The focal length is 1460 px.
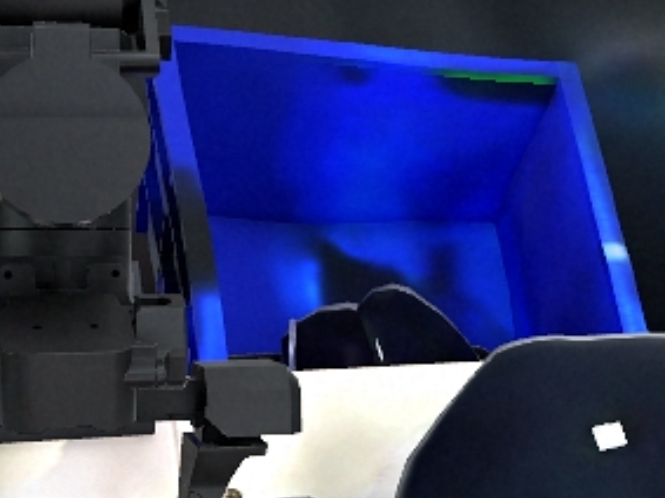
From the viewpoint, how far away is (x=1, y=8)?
0.568m

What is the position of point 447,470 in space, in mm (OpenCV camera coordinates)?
(71, 136, 888)

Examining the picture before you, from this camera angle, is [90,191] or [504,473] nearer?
[90,191]

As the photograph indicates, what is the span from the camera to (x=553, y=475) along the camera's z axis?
888 mm

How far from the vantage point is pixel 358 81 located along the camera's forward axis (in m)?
1.588

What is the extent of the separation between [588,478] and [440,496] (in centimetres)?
9.5

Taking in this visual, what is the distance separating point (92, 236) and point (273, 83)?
3.371ft

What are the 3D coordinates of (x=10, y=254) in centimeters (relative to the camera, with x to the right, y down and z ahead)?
(-12.4, 0.3, 57.2)

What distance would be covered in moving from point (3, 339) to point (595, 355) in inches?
21.23

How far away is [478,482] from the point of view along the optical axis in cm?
88.0

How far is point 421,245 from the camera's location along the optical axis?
176.1 cm

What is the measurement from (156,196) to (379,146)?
0.260m

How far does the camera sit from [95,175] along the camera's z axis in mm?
499

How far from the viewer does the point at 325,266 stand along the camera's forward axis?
5.657 feet

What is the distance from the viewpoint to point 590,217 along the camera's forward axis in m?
1.472

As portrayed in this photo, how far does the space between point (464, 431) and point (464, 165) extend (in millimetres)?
820

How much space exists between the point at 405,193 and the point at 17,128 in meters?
1.261

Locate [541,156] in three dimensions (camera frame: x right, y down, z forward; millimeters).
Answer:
(235, -104, 1637)

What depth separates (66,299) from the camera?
1.838 ft
